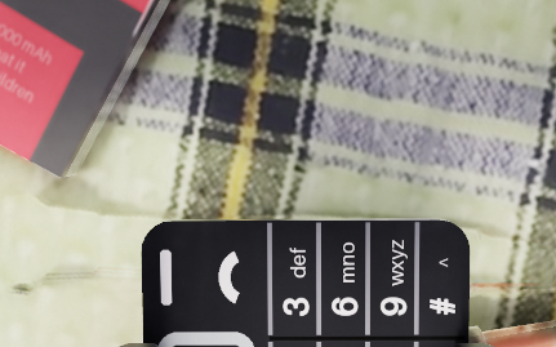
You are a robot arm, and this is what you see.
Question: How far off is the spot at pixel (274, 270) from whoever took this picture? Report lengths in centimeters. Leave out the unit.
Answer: 10.6

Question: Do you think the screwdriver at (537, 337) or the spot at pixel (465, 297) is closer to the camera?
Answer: spot at pixel (465, 297)

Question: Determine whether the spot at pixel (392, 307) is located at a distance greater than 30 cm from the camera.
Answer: nope

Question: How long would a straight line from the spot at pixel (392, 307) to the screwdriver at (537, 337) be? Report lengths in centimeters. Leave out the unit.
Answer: 6.2

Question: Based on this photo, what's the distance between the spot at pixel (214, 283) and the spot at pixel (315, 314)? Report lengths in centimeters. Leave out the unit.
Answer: 1.4

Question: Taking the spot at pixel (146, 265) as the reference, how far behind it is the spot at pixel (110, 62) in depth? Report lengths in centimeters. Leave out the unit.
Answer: 5.0

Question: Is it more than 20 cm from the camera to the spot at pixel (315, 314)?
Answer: nope

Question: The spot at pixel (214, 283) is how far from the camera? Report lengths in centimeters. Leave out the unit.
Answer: 10.7

